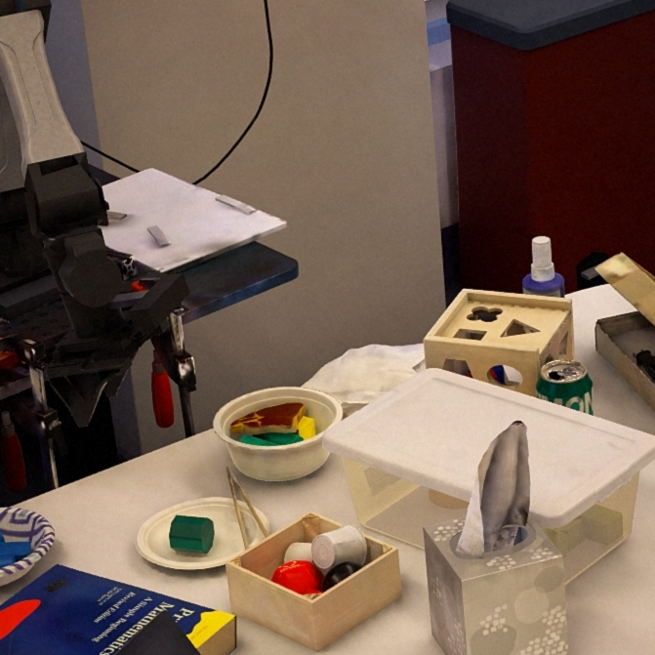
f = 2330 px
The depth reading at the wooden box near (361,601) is 245 cm.
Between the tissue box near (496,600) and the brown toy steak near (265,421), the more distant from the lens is the brown toy steak.
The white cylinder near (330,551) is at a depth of 248 cm.
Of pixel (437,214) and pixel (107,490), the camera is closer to pixel (107,490).
